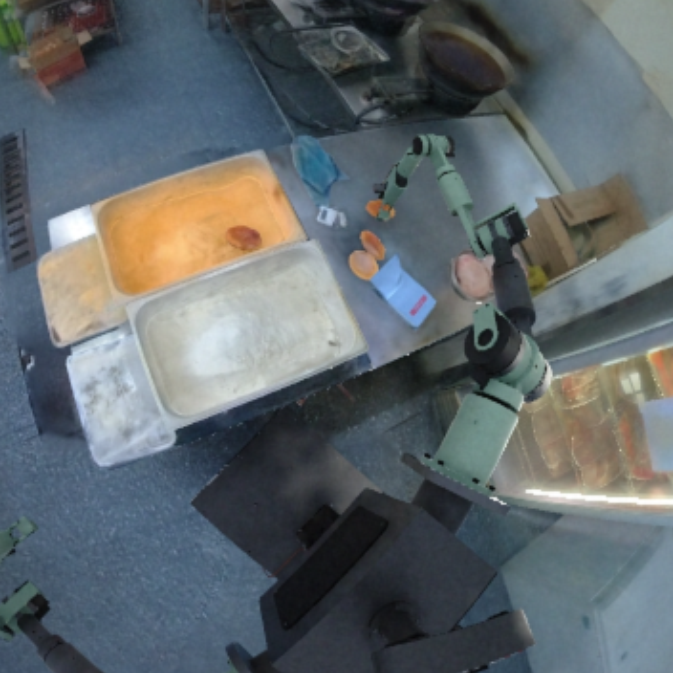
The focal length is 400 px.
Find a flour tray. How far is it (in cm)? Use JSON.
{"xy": [220, 320], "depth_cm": 105.2}
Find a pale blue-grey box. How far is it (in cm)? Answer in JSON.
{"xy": [612, 610], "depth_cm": 99.1}
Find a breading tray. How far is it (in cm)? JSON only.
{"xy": [176, 222], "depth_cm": 111.9}
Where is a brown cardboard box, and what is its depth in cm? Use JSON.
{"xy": [547, 239], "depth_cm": 119.5}
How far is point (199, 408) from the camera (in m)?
0.964
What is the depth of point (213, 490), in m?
1.354
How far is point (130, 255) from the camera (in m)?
1.070
